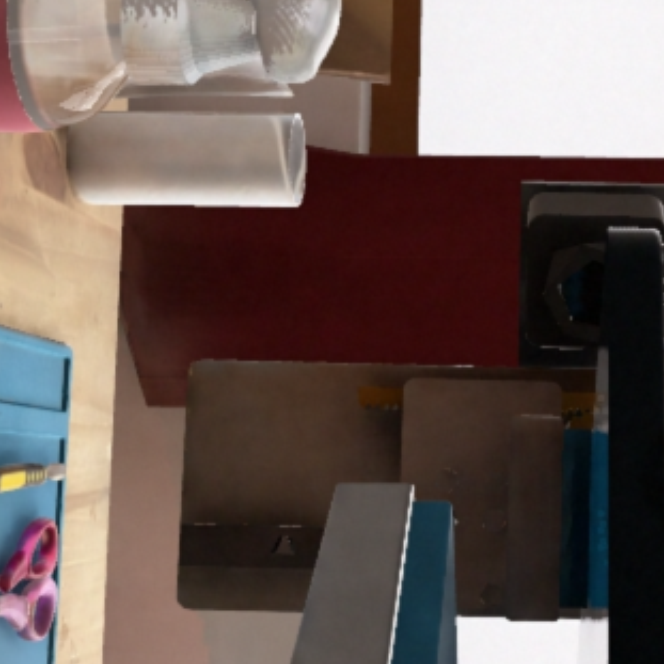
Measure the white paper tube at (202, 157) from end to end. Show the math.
Real size ≈ 11.7 cm
Endpoints: (66, 156), (305, 159)
Size in pixels = √((305 − 66)² + (159 − 156)²) = 239 px
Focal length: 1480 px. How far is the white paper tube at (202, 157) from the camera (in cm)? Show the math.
Distance = focal length × real size ÷ size in pixels = 1480 × 11.7 ÷ 239 = 72.5 cm
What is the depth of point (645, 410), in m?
0.12
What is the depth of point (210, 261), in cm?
126.3
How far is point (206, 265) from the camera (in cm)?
126.5
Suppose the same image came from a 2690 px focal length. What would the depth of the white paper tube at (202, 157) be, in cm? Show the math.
Distance = focal length × real size ÷ size in pixels = 2690 × 11.7 ÷ 239 = 131.7 cm
